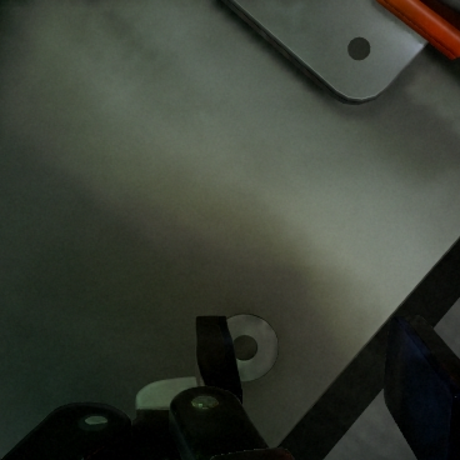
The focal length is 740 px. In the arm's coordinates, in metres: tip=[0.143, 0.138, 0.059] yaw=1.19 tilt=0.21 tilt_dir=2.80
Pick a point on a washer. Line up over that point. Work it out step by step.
Washer: pixel (266, 340)
Where the gripper would land: (276, 319)
Error right in the picture ≈ -0.003 m
Error up in the picture ≈ -0.006 m
Picture right, in the arm's axes = (cos(yaw), sin(yaw)) = (cos(1.19), sin(1.19)) = (0.372, 0.928)
Picture up, in the arm's axes = (-sin(yaw), cos(yaw)) = (-0.928, 0.372)
Move = error right × picture right + error up × picture up = -0.003 × (0.372, 0.928) + (-0.006) × (-0.928, 0.372) = (0.004, -0.005) m
New position = tip + move = (0.143, 0.138) + (0.004, -0.005) = (0.147, 0.133) m
Length of the move = √(0.004² + (-0.005)²) = 0.006 m
Lined up before moving (within 0.02 m)? 0.006 < 0.02, so yes
